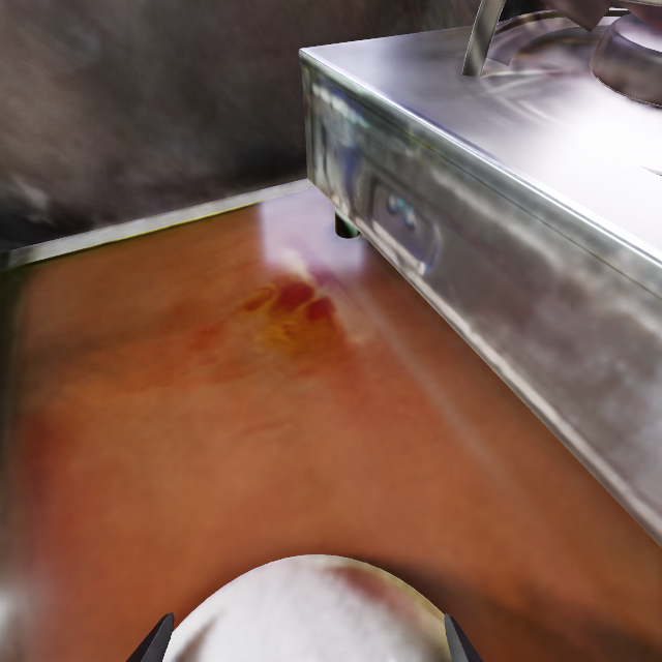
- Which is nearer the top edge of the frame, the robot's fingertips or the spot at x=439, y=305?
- the spot at x=439, y=305
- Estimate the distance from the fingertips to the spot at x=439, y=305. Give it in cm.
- approx 13.7 centimeters
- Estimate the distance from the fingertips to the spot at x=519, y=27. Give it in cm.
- approx 32.4 centimeters
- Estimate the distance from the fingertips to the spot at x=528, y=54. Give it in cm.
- approx 29.7 centimeters
